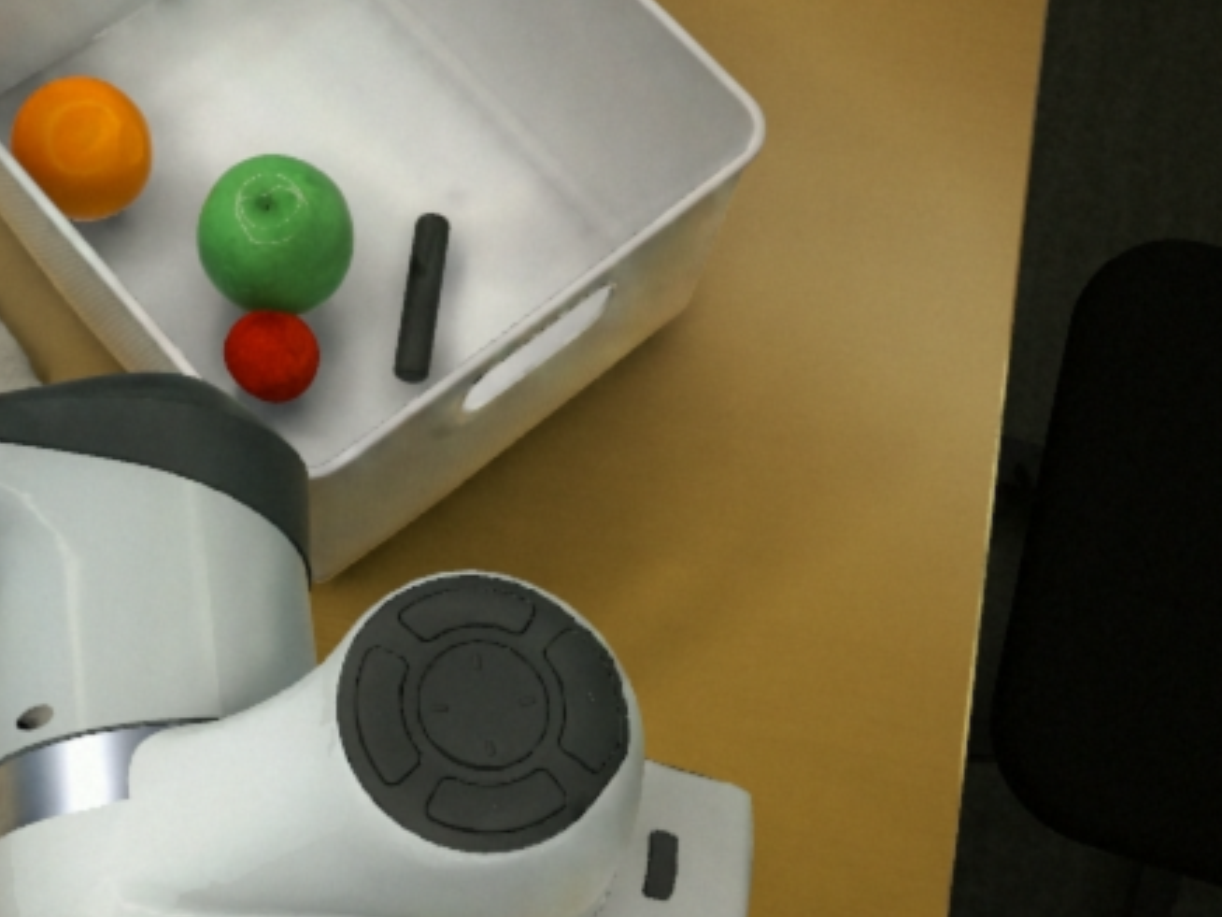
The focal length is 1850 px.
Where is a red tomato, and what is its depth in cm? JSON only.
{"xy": [256, 357], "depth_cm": 93.4}
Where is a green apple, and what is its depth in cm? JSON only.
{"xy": [284, 225], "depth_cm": 92.3}
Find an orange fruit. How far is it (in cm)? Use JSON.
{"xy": [68, 147], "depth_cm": 96.3}
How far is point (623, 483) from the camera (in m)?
0.957
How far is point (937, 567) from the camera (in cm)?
93.7
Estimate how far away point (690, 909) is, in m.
0.565
